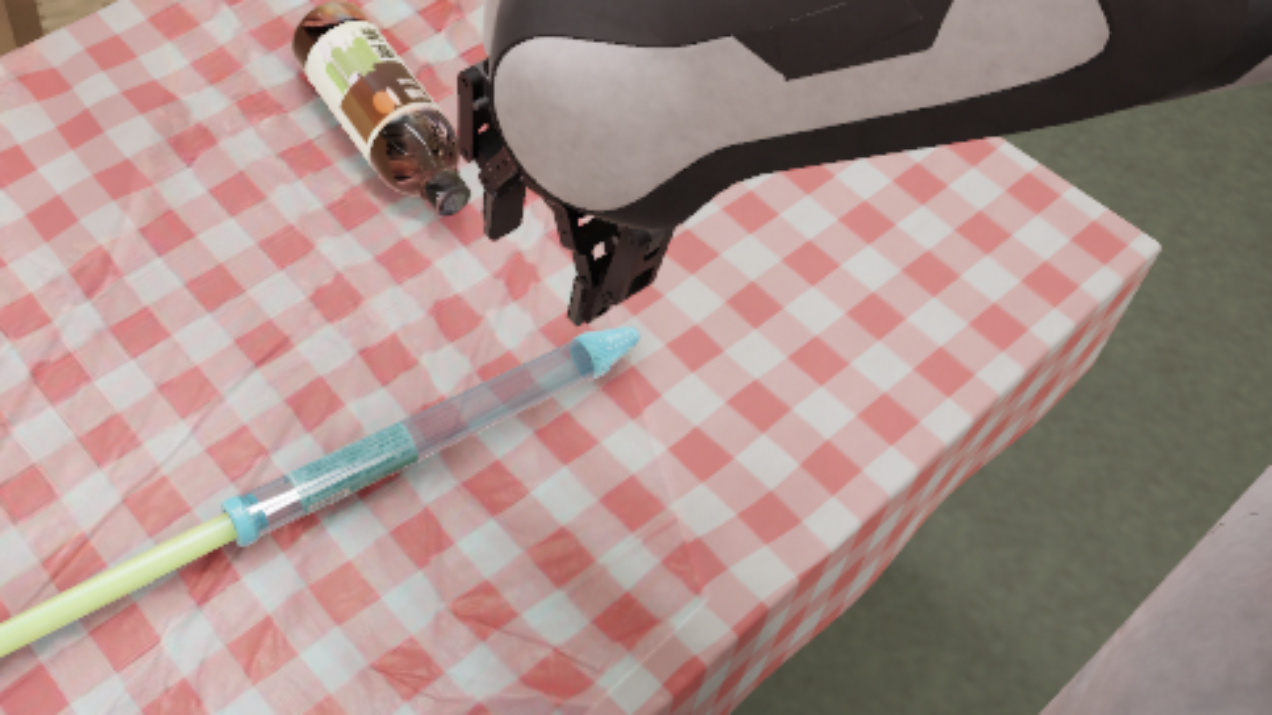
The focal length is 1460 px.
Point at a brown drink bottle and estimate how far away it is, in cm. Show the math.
Position in the image: (358, 59)
Edge pixels: (342, 124), (409, 73)
Apparent size = √((409 - 342)² + (124 - 73)²) = 84 px
Real size ≈ 6.2 cm
Depth = focal length · real size / apparent size = 1460 · 6.2 / 84 = 107.8 cm
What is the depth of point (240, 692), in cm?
84.4
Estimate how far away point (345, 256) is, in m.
1.05
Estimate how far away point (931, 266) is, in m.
1.06
